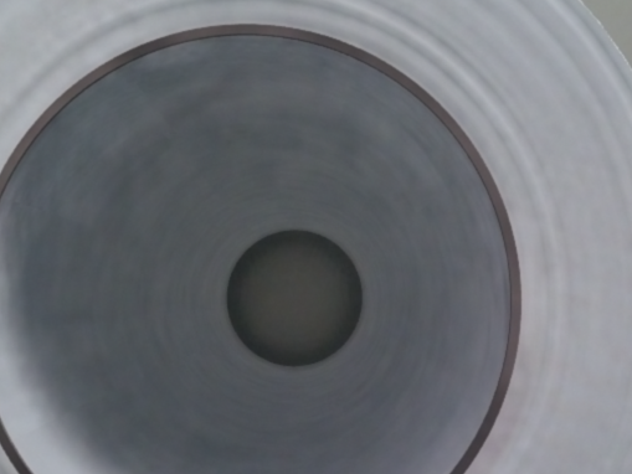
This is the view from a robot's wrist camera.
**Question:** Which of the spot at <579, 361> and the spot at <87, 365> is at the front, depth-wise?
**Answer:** The spot at <579, 361>

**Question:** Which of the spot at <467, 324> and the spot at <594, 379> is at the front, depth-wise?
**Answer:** The spot at <594, 379>

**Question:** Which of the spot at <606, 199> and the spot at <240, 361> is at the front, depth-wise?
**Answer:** The spot at <606, 199>

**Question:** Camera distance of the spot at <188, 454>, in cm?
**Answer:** 12.8 cm

